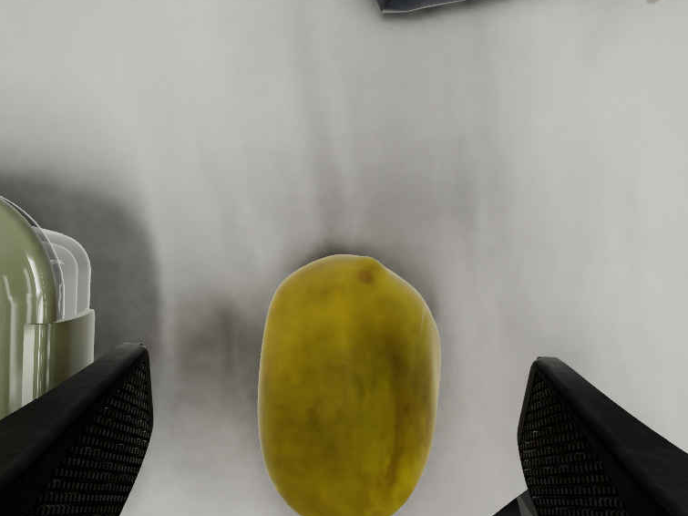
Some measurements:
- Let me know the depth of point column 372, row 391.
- around 13cm
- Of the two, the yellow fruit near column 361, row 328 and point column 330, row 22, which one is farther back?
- point column 330, row 22
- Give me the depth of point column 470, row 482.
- around 18cm
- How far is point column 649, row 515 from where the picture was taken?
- around 7cm
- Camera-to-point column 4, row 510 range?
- around 7cm
